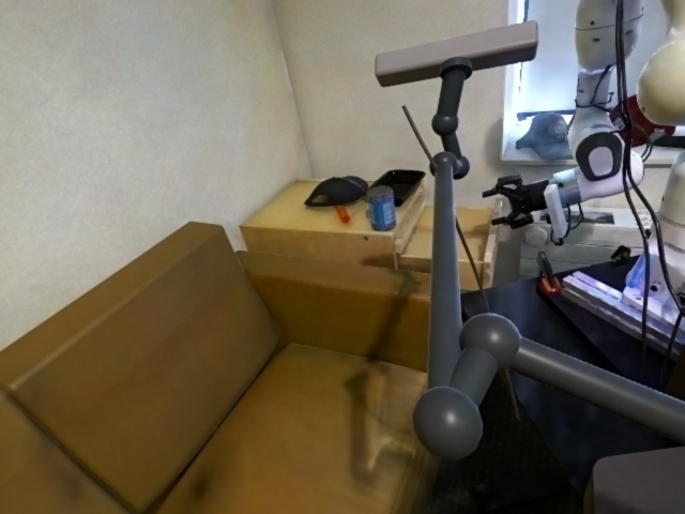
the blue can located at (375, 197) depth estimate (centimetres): 107.4
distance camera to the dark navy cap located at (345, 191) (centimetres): 127.3
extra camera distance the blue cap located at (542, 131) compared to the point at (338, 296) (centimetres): 26.5
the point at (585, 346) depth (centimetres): 66.2
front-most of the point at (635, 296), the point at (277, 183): point at (635, 296)
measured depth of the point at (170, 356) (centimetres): 91.8
